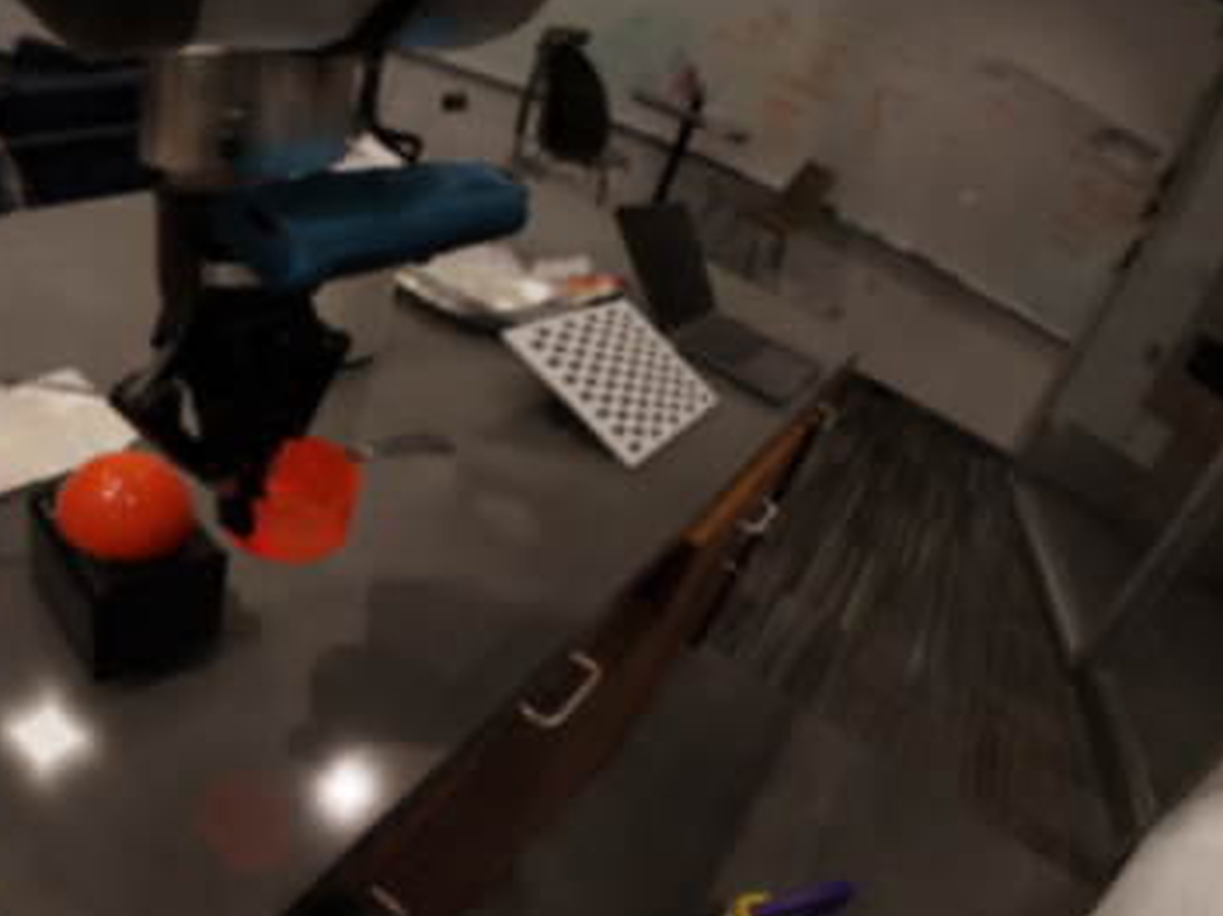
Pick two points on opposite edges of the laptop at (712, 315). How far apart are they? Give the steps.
Actual span ~ 38.6 cm
Opposite edges: (619, 205), (784, 400)
Apparent span = sqrt((784 - 619)**2 + (400 - 205)**2) = 255 px
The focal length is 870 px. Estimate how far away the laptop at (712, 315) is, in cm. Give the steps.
Depth = focal length * actual span / apparent span = 870 * 38.6 / 255 = 131.7 cm
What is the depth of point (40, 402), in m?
0.667
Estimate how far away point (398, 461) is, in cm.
78.7
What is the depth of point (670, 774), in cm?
186.3
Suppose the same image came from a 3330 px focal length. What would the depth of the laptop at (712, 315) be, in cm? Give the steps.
Depth = focal length * actual span / apparent span = 3330 * 38.6 / 255 = 504.1 cm
